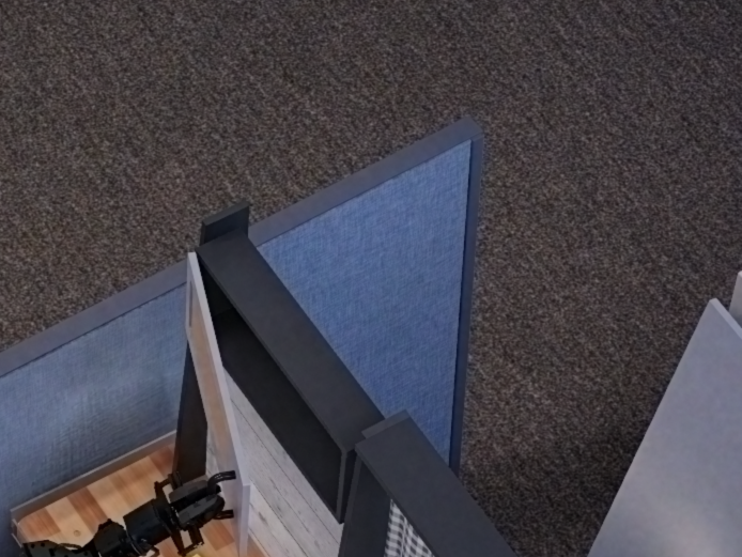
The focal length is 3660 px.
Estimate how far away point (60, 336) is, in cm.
435.0
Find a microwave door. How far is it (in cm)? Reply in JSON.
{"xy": [209, 366], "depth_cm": 411.1}
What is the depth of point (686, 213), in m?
5.438
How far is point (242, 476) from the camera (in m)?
3.956
